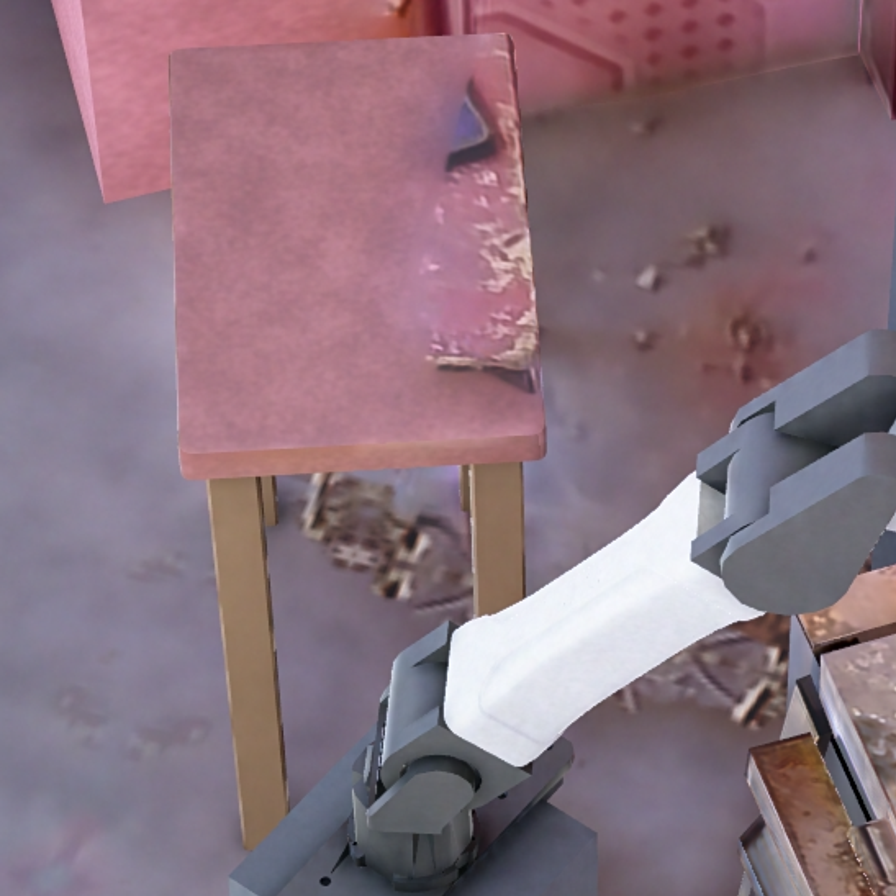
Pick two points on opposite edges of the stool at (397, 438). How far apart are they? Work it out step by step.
Physical span ≈ 22.0 cm
Opposite edges: (178, 451), (546, 430)
Apparent span = sqrt((546 - 178)^2 + (451 - 430)^2) = 369 px
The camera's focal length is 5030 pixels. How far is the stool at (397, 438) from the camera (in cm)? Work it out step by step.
Distance from the camera = focal length * physical span / apparent span = 5030 * 22.0 / 369 = 299.9 cm
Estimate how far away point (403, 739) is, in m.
2.555
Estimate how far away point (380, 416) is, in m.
3.018
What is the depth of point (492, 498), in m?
3.082
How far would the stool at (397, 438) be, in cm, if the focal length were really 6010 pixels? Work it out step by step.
Distance from the camera = focal length * physical span / apparent span = 6010 * 22.0 / 369 = 358.3 cm
